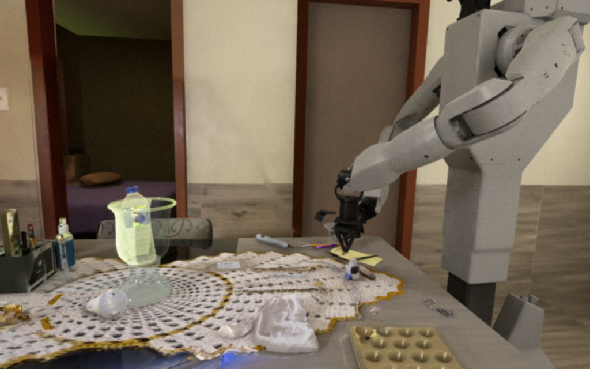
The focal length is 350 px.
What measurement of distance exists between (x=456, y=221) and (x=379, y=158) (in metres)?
0.531

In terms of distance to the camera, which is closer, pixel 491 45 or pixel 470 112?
pixel 470 112

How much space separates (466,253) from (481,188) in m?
0.239

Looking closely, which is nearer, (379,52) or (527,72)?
(527,72)

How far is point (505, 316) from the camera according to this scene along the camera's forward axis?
137.3cm

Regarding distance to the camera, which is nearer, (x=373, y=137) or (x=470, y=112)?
(x=470, y=112)

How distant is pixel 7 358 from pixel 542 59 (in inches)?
49.80

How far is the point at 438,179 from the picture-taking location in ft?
8.255

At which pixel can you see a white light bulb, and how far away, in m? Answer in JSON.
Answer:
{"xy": [116, 299], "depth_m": 0.828}

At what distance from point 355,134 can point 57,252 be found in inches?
75.20

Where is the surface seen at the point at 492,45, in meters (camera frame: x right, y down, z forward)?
(0.605, -0.425, 1.070)

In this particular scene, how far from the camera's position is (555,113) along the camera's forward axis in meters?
1.155

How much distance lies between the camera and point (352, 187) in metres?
1.016

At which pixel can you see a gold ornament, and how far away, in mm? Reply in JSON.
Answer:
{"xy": [11, 316], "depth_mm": 778}

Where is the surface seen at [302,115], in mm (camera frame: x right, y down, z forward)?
(51, -455, 2306)

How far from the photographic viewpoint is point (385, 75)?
2449mm

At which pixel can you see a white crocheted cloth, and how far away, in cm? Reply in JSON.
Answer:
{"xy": [43, 311], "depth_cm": 86.6}

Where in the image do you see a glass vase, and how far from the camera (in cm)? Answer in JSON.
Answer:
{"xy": [142, 239], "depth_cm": 87.9}

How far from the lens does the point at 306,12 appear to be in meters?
2.210

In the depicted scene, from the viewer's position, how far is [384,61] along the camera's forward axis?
2.433 m

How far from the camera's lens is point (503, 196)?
116.2 cm
